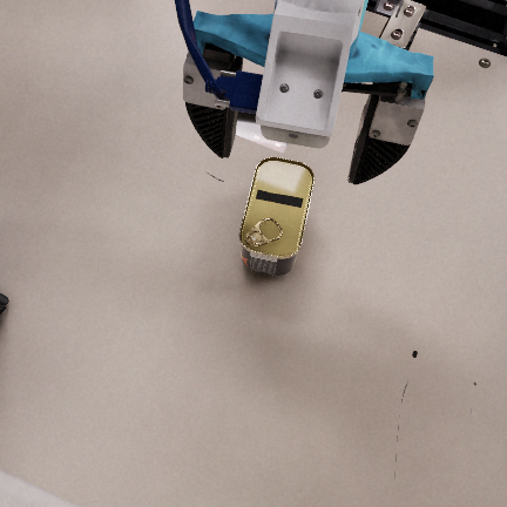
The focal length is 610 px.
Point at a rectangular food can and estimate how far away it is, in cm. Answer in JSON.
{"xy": [278, 184], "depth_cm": 55.4}
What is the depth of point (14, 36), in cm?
67.3
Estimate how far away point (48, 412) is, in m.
0.510
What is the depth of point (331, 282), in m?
0.569
